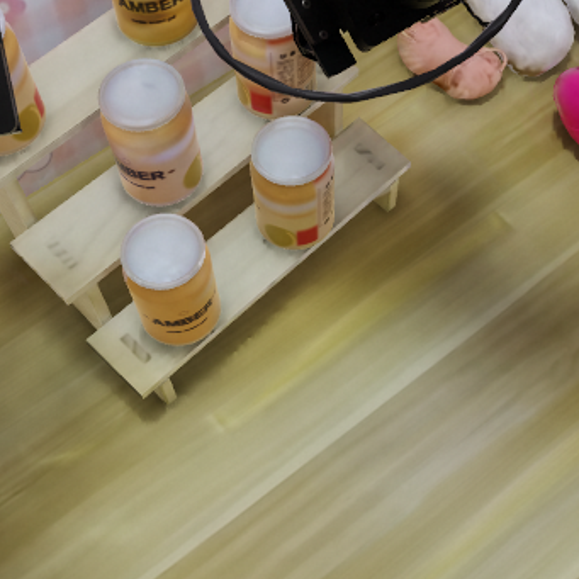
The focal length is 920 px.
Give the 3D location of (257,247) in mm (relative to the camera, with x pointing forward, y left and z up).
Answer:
(745, 26, 34)

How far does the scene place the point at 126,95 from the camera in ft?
2.06

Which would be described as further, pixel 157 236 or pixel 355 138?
pixel 355 138

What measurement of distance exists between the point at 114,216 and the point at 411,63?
1.126 ft

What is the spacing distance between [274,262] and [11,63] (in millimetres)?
254

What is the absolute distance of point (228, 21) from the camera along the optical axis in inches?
27.75

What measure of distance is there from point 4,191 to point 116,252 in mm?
91

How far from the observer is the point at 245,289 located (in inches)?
28.60

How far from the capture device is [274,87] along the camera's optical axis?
45.7cm

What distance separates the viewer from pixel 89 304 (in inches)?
27.81

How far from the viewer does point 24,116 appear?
0.63 m

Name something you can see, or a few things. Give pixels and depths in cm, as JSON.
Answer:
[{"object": "orange jar", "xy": [277, 167], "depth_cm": 67.0}]

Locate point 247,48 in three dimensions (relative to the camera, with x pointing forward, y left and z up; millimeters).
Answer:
(665, 31, 173)

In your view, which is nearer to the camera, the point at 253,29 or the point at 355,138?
the point at 253,29

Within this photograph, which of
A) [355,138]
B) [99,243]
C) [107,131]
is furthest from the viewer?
[355,138]

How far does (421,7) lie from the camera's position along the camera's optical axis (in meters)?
0.54

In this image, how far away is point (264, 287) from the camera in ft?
2.38

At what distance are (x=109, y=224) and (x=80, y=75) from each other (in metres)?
0.11
